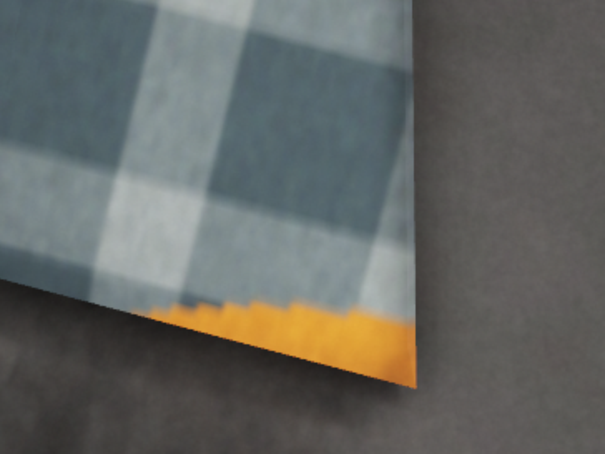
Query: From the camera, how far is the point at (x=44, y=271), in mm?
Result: Roughly 199 millimetres.
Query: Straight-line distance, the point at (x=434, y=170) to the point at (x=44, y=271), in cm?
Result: Approximately 6.6 centimetres.
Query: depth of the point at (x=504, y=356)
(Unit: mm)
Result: It's 208 millimetres away.
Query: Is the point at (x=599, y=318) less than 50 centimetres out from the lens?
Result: Yep.
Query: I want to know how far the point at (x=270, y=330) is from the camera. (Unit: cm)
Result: It's roughly 19.7 centimetres from the lens.
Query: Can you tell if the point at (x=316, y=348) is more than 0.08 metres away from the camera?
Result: Yep.
